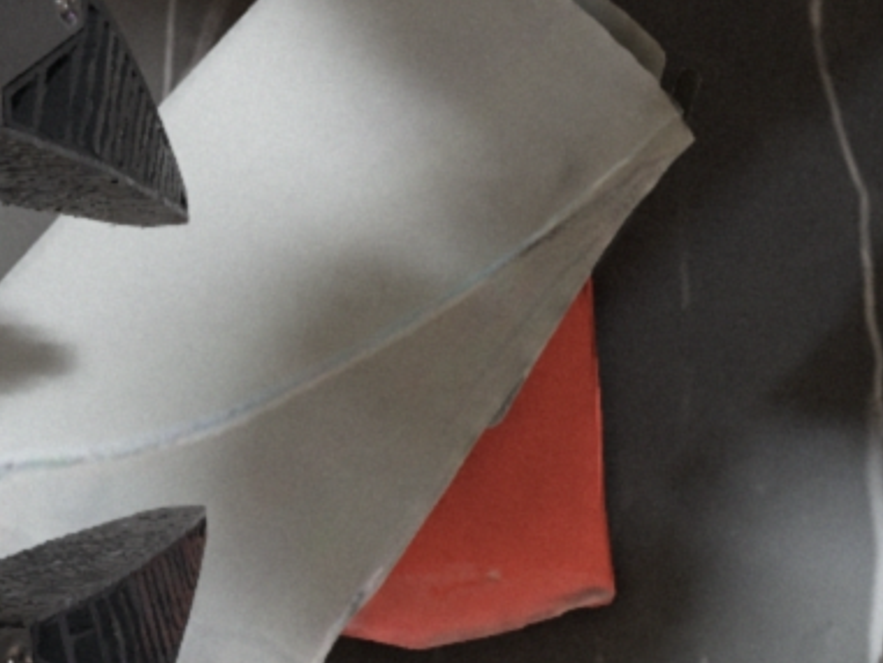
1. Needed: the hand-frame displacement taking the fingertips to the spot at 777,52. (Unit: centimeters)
13.6 cm to the right / 11.8 cm up / 23.1 cm forward.
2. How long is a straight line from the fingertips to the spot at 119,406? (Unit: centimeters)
9.2 cm.
